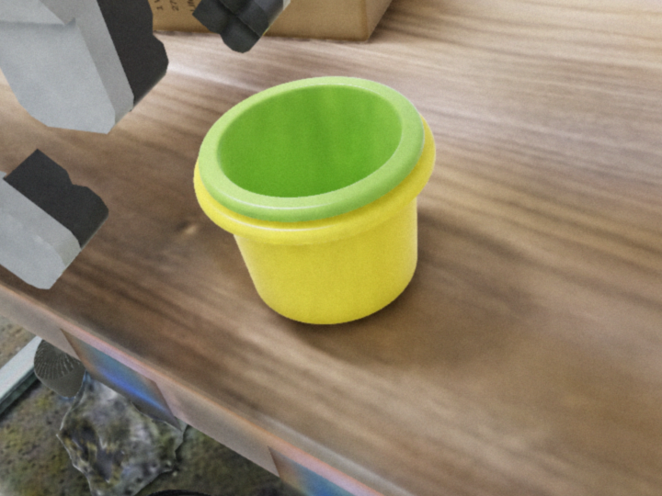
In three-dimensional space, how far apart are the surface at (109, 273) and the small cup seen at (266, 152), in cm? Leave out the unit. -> 5.7
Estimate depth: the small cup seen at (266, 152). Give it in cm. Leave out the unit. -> 17.8
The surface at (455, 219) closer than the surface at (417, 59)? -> yes
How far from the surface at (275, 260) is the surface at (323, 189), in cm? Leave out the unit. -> 4.2
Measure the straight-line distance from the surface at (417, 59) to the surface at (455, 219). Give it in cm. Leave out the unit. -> 8.6
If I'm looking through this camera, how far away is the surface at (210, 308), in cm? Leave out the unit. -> 18.0
